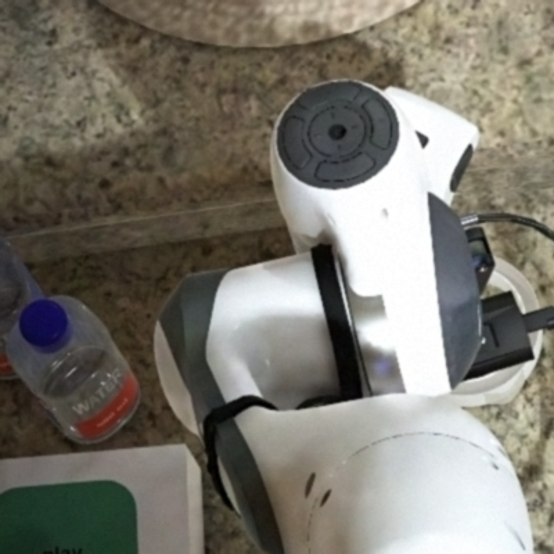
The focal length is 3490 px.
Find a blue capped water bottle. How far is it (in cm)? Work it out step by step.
Location: (87, 409)
Opposite edges: (35, 398), (113, 341)
Span in the image = √((113 - 35)² + (398 - 341)²) = 97 px
True span ≈ 6.5 cm
Distance from the camera = focal length × true span / span in the image = 3490 × 6.5 / 97 = 233.9 cm
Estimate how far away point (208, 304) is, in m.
1.928
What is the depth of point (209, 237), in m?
2.355
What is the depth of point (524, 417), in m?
2.298
